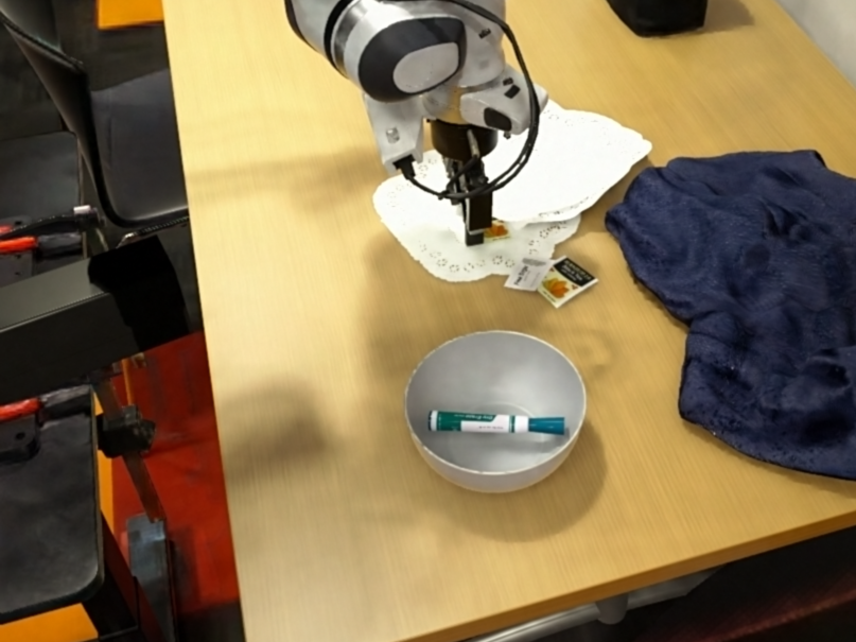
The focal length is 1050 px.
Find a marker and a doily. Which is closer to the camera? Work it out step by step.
Marker: at (467, 419), depth ≈ 100.2 cm
Doily: at (564, 187), depth ≈ 129.5 cm
Depths: 100.2 < 129.5
Closer to the camera: marker
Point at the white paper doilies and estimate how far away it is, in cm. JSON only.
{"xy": [418, 219], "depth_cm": 125.2}
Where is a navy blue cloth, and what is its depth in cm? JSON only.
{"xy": [811, 279], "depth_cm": 115.5}
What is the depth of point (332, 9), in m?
0.982
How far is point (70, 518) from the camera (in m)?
0.842
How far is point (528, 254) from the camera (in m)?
1.214
